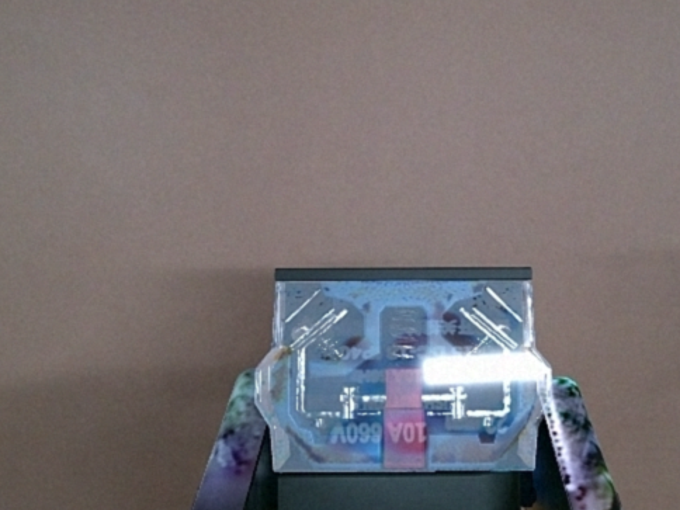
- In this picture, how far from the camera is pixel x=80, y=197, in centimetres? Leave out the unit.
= 21.0
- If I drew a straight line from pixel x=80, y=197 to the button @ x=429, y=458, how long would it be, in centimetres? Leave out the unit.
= 16.2
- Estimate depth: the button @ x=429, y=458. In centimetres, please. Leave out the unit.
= 8.1
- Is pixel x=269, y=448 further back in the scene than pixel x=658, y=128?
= no
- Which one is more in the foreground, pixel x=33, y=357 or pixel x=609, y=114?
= pixel x=609, y=114
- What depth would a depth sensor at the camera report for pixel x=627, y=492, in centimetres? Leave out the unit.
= 20.1
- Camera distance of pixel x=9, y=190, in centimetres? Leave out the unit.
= 21.3
